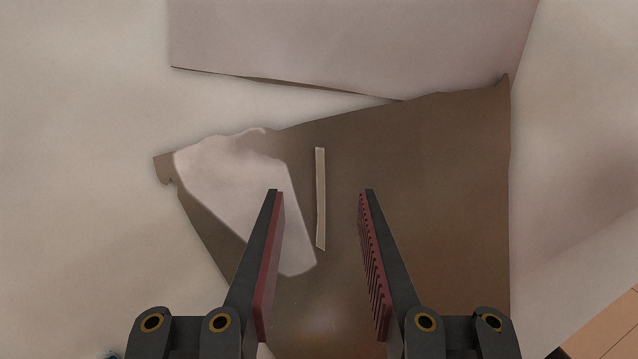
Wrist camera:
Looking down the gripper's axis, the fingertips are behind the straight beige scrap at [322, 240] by three centimetres.
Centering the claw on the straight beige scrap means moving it zero centimetres to the right and five centimetres down.
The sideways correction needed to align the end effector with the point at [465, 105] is nine centimetres to the right.
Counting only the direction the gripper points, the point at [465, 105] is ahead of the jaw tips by six centimetres.
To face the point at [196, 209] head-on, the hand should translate nine centimetres to the left and three centimetres down.
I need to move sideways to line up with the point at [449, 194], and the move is nine centimetres to the right.
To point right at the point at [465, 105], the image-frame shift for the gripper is up.
